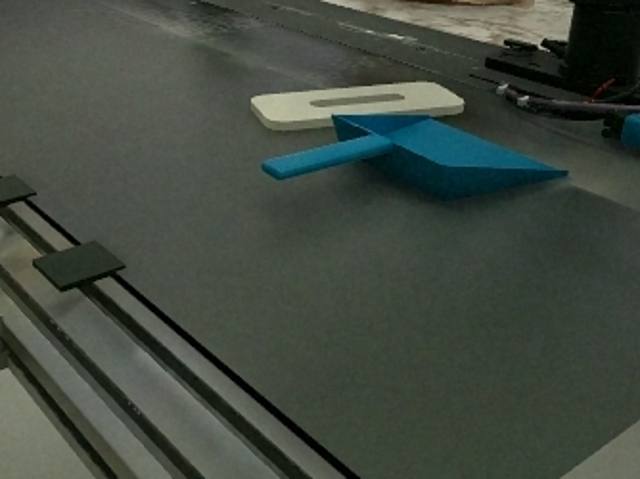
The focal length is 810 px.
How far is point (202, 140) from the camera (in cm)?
58.1
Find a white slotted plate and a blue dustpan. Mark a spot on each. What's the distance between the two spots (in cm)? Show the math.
White slotted plate: pixel (313, 114), depth ≈ 61.2 cm
Blue dustpan: pixel (428, 140), depth ≈ 57.7 cm
Gap across the image ≈ 8.4 cm
Depth gap = 61.2 - 57.7 = 3.5 cm
Straight-line distance = √(gap across the image² + depth gap²) = √(8.4² + 3.5²) = 9.1 cm
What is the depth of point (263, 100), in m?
0.64
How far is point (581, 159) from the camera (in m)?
0.55
